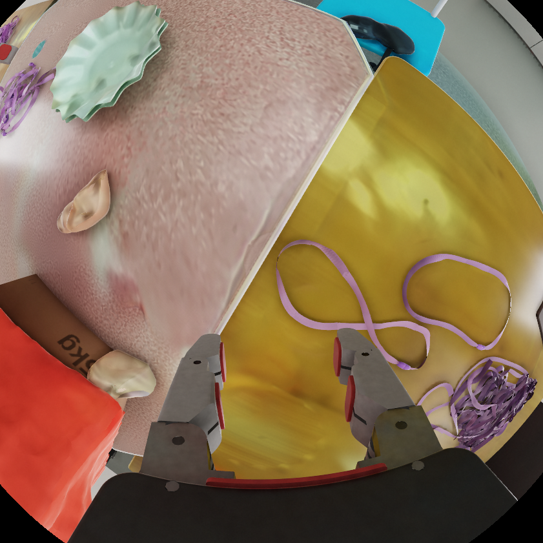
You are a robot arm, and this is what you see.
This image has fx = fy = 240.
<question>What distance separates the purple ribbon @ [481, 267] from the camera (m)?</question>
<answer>0.247 metres</answer>
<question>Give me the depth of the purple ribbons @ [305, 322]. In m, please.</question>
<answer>0.273 metres</answer>
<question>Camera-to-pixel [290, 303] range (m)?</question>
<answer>0.266 metres</answer>
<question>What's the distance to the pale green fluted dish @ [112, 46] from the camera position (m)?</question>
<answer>0.178 metres</answer>
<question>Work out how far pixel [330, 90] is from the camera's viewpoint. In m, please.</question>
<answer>0.197 metres</answer>
